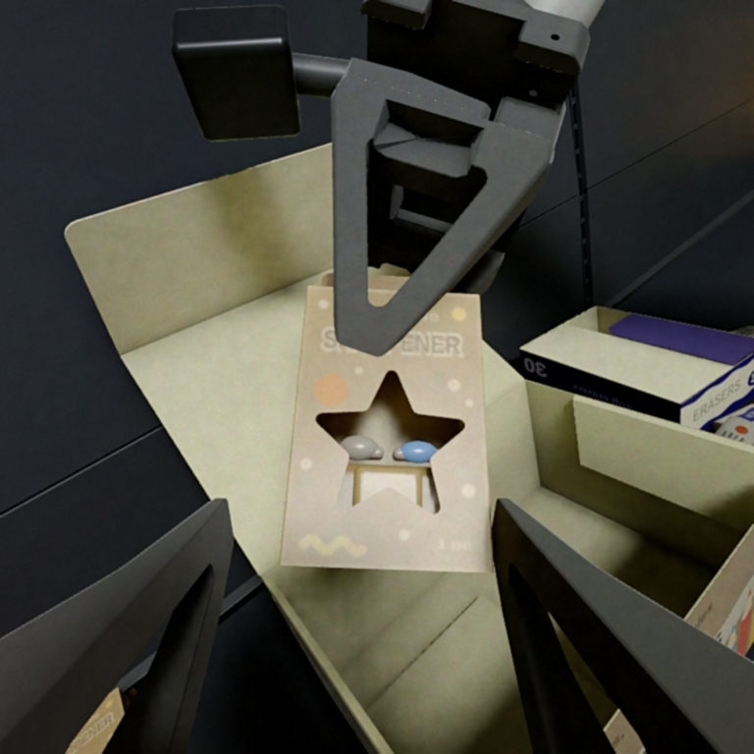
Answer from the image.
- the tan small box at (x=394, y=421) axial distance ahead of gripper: 45 millimetres
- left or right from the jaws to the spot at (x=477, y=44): Right
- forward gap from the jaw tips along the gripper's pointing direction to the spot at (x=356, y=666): 87 millimetres
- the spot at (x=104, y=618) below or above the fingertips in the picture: Below
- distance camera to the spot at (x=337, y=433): 153 millimetres
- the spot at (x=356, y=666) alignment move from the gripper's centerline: 7 millimetres left, 206 millimetres down
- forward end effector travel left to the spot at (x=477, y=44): 83 millimetres
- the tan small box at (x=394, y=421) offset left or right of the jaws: 10 millimetres right
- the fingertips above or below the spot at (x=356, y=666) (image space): Above
